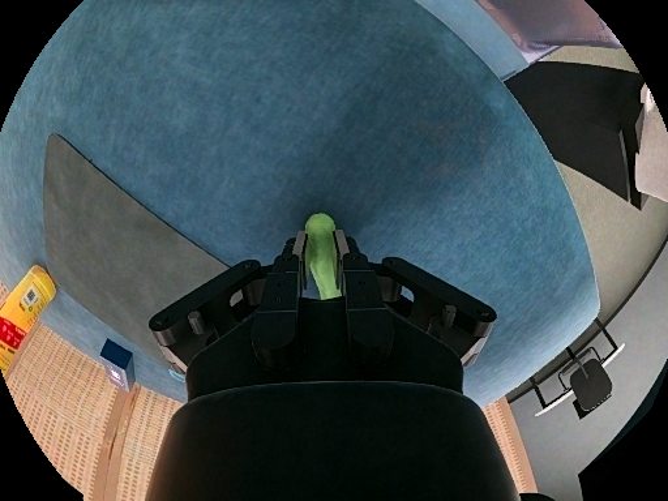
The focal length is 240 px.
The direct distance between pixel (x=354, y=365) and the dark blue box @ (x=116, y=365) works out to 41.4 centimetres.
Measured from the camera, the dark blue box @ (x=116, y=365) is 24.1 centimetres away.
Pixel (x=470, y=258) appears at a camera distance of 19.6 centimetres.
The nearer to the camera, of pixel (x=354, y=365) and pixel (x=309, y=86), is pixel (x=354, y=365).
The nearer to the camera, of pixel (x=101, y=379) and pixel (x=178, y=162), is pixel (x=178, y=162).
